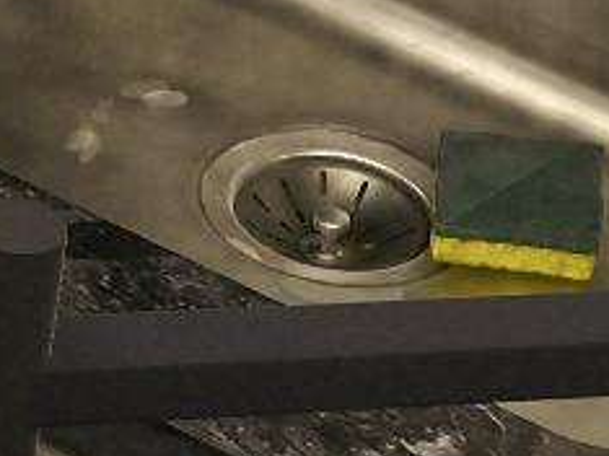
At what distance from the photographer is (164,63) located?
205.5cm

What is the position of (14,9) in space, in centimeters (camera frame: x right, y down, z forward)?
(-12.7, -9.6, 206.9)

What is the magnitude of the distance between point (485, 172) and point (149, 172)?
0.467ft

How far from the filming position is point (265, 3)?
6.877ft

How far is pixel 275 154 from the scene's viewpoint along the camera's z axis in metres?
2.017

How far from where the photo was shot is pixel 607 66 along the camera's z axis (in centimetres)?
203.9

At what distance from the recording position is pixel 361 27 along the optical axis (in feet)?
6.835

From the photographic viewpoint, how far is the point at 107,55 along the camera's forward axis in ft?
6.732

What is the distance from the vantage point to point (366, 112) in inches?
80.57

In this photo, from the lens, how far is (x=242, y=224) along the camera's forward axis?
6.510 feet

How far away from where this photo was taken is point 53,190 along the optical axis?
1.961 m

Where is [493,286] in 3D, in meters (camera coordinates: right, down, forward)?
(0.079, 0.024, 1.953)

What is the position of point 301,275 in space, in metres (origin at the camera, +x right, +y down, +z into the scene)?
(-0.001, 0.020, 1.942)
